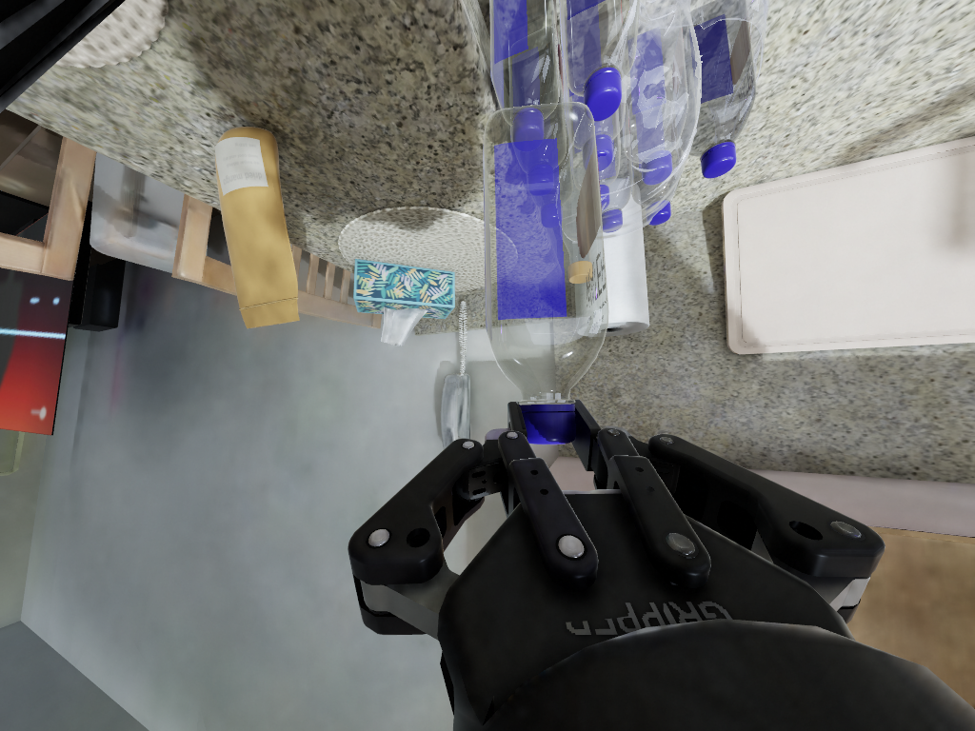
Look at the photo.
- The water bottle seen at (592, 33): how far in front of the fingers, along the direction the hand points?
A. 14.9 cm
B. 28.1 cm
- A.
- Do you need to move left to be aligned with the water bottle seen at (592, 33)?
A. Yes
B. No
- B.
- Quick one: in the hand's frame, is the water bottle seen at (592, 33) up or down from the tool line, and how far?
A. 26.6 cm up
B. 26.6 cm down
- A.
